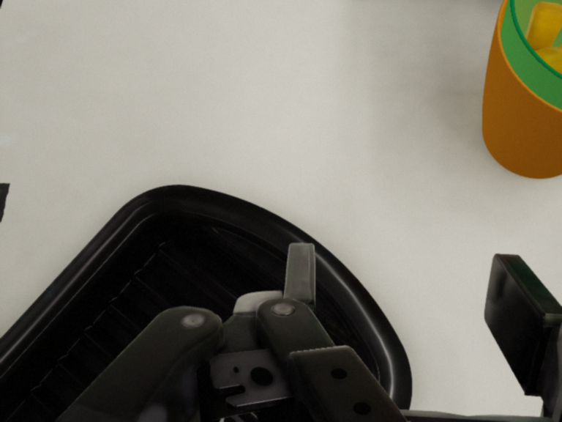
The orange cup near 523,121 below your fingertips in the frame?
no

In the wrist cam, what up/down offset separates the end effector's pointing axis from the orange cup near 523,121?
up by 1.2 inches

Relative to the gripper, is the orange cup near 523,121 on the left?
no

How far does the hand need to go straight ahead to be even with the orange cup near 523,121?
3.2 inches

